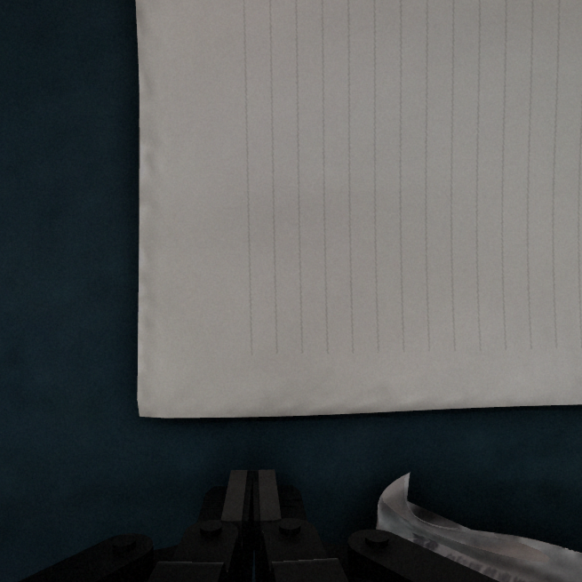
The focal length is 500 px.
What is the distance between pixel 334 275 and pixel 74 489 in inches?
4.40

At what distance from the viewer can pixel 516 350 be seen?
0.162 m

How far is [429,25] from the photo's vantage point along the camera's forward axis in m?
0.167

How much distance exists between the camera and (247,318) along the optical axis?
15.8 cm

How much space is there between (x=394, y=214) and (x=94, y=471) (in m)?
0.129

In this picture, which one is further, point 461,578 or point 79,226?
point 79,226

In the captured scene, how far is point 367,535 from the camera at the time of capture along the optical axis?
0.333 feet

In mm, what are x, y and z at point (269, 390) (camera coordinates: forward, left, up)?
(154, 7, -32)

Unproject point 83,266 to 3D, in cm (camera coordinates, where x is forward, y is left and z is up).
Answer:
(16.4, 7.0, 0.8)

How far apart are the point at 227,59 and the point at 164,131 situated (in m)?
0.029

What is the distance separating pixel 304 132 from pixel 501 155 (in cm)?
6.2

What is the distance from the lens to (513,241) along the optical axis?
0.547 ft

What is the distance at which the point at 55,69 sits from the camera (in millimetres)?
170

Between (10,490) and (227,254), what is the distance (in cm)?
10.8

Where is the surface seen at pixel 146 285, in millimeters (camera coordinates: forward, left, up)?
(157, 46, 1)

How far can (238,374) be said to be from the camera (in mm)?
154

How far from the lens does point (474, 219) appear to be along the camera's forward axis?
166mm

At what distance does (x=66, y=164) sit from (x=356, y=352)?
0.114m

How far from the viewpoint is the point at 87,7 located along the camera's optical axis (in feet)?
0.566

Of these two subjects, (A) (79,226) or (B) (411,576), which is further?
(A) (79,226)
